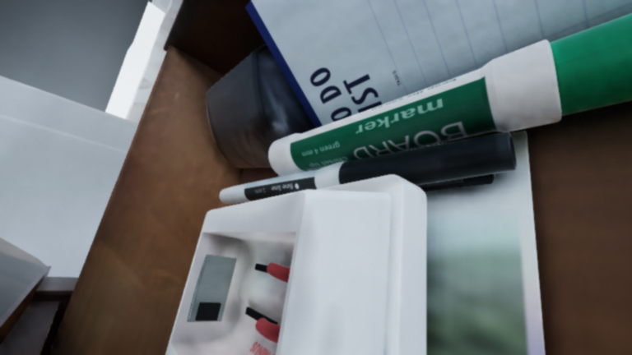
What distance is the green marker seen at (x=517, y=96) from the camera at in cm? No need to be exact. It's roughly 5 cm from the lens.
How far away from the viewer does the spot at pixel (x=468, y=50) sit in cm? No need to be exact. Its depth is about 7 cm.
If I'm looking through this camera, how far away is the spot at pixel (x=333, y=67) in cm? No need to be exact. The depth is 10 cm.
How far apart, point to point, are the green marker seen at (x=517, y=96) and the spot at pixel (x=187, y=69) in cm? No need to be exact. roughly 19 cm
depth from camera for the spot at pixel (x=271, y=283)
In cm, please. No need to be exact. Roughly 8 cm.
